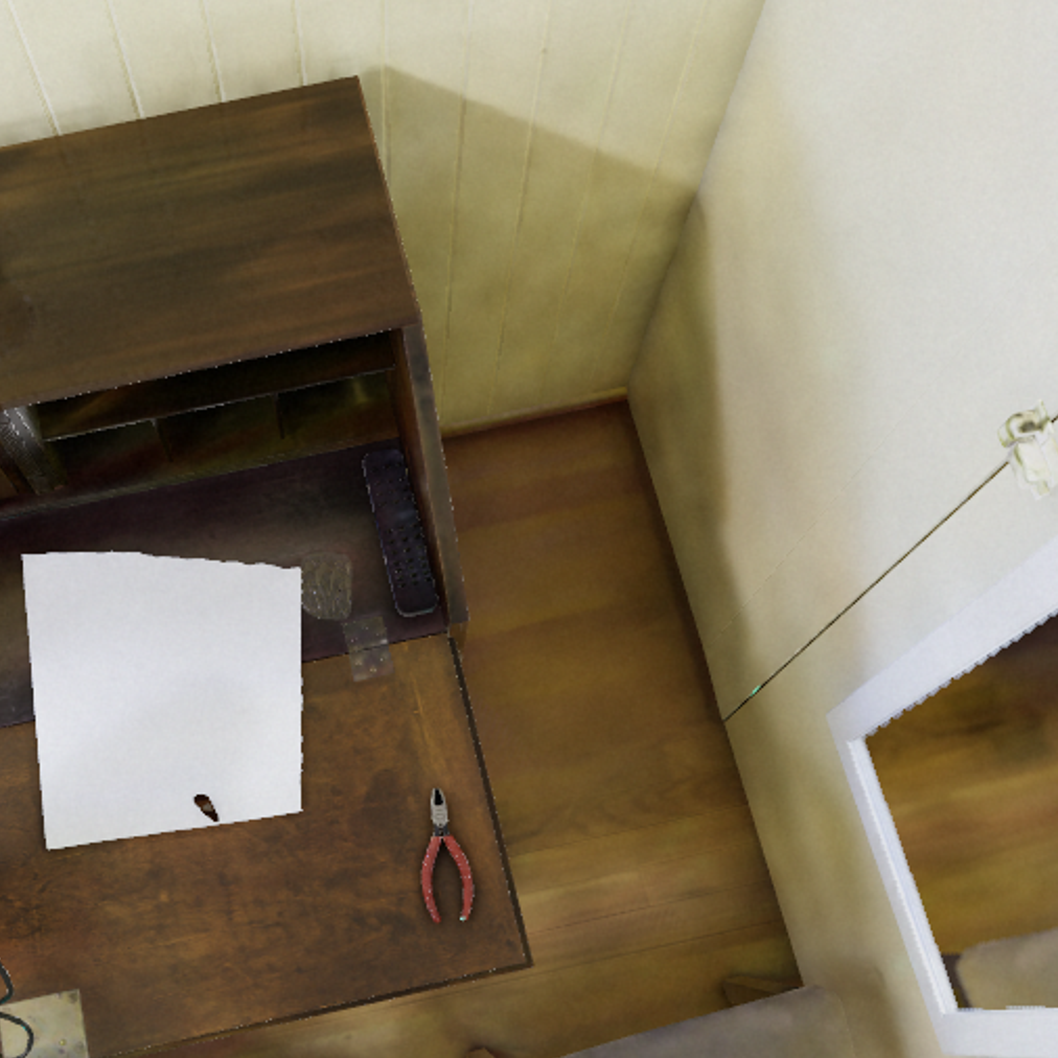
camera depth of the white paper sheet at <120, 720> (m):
1.51
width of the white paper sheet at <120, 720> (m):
0.27
